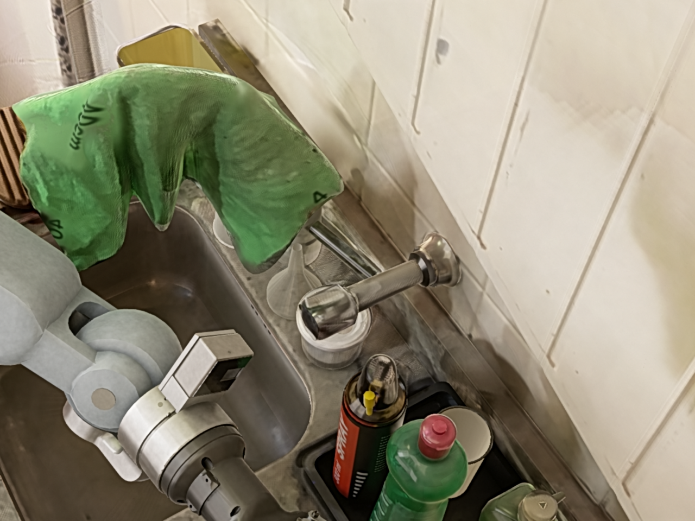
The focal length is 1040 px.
Need depth of the spot at pixel (329, 18) from the camera.
a) 1.557 meters
b) 1.058 meters
c) 0.488 meters
d) 0.719 meters
Answer:
b) 1.058 meters
What's the range from the camera to the spot at pixel (126, 496)?
a) 3.299 meters
b) 1.249 meters
c) 2.030 meters
Answer:
b) 1.249 meters
Find the distance between the green cloth at (109, 120) and the camera.
a) 0.870 meters
b) 0.582 meters
Answer:
a) 0.870 meters
Distance of the spot at pixel (370, 35) from camera < 0.4 meters?
a) No
b) Yes
Answer:
a) No
Would the spot at pixel (240, 393) be more than 0.6 meters from the camera in this shot?
a) No
b) Yes
Answer:
b) Yes
